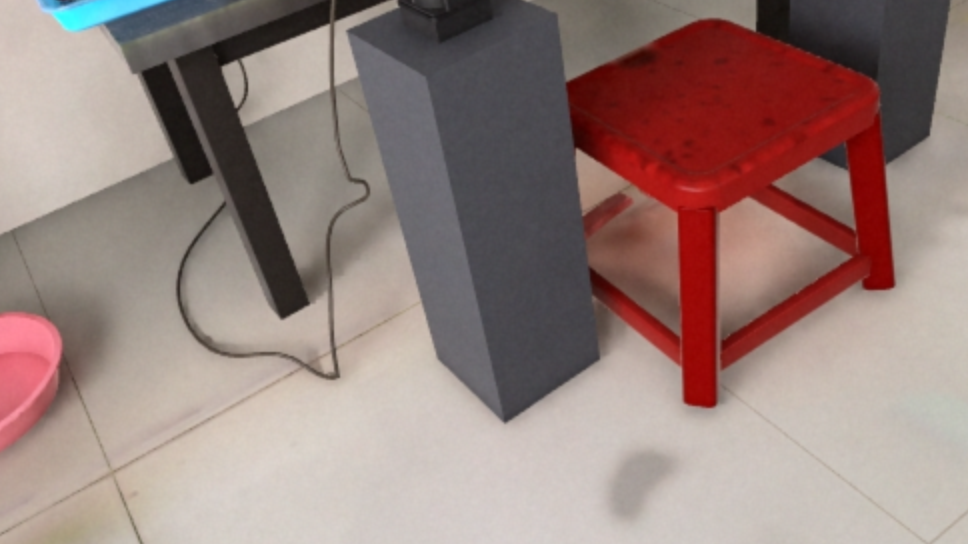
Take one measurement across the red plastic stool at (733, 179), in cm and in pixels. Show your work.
Physical size ≈ 39.6 cm
Endpoints: (714, 18), (755, 349)
Size in the image = √((755 - 714)² + (349 - 18)²) = 334 px
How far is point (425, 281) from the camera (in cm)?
102.6
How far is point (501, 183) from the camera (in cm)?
86.8
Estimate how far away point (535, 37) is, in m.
0.81
